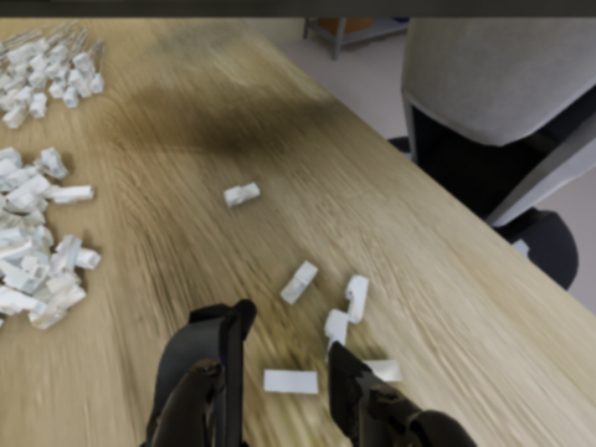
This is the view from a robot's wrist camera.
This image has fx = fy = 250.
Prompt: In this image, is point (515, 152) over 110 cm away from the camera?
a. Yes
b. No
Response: b

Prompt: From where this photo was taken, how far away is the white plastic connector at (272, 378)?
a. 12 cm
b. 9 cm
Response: a

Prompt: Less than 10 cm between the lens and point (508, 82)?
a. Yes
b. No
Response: b

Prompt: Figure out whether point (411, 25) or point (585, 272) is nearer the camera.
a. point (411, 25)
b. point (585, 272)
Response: a

